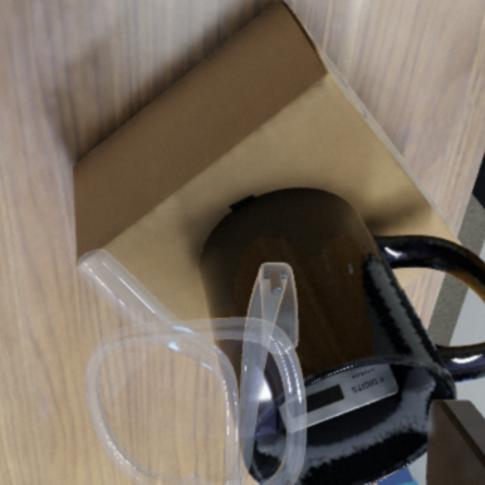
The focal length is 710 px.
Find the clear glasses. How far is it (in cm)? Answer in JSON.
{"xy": [230, 430], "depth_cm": 15.1}
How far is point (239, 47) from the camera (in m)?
0.374
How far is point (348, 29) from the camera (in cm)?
40.2
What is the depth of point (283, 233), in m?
0.316
